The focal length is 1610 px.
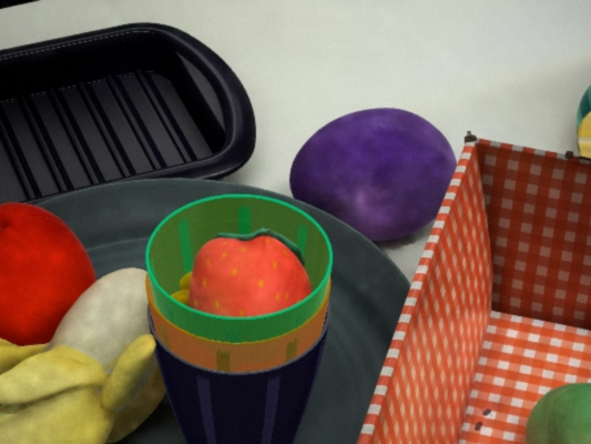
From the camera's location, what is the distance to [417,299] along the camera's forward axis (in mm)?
678

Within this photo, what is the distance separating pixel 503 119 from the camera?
941 millimetres

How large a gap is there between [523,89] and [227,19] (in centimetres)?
19.3

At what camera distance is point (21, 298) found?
721mm

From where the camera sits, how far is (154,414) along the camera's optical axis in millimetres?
752

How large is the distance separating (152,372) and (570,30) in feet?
1.331

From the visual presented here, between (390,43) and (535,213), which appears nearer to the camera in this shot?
(535,213)

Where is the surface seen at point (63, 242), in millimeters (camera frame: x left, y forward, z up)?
(107, 742, -9)

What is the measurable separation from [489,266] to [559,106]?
201 millimetres

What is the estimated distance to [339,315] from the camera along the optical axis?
80.3cm

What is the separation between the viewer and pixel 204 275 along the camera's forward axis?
669mm

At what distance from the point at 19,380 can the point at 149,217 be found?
0.170 metres

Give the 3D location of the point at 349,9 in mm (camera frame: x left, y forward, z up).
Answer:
(-35, 1027, 136)

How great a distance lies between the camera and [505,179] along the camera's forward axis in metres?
0.765

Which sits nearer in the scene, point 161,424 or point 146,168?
point 161,424

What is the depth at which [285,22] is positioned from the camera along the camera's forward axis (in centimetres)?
101.5

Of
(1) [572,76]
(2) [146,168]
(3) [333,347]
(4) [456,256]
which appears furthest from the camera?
(1) [572,76]
